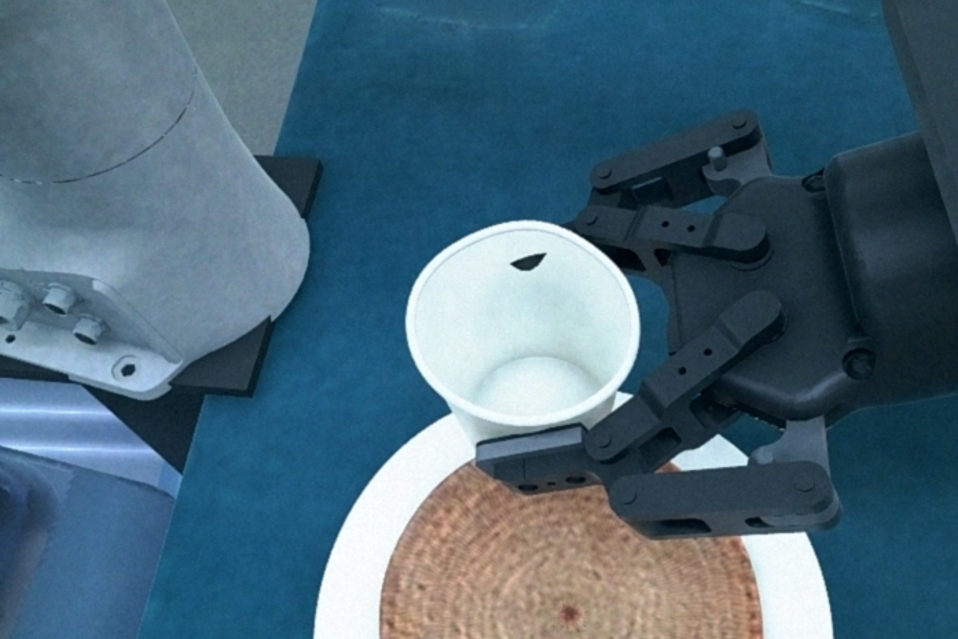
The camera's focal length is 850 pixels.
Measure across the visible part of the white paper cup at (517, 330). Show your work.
Physical size ≈ 7.1 cm
Edge pixels: (411, 350), (637, 309)
Apparent size = √((637 − 411)² + (350 − 309)²) = 230 px
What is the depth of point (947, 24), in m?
0.184
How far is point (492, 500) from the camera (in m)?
0.368
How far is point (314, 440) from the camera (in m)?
0.467
